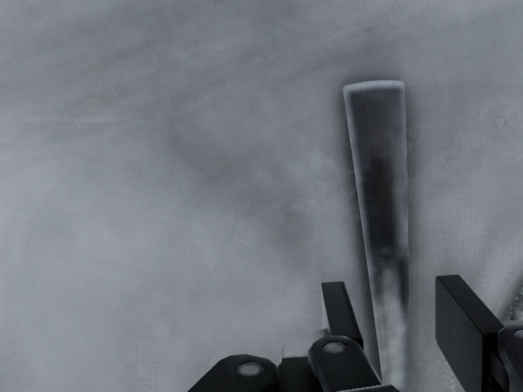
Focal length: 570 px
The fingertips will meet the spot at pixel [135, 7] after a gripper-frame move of 0.072 m left, 0.087 m up and 0.009 m forward.
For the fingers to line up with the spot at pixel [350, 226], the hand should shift 0.008 m left.
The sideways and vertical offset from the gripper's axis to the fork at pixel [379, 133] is 0.001 m left and 0.050 m up.
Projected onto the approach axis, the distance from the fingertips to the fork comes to 0.020 m.
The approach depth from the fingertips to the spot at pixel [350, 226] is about 0.024 m.
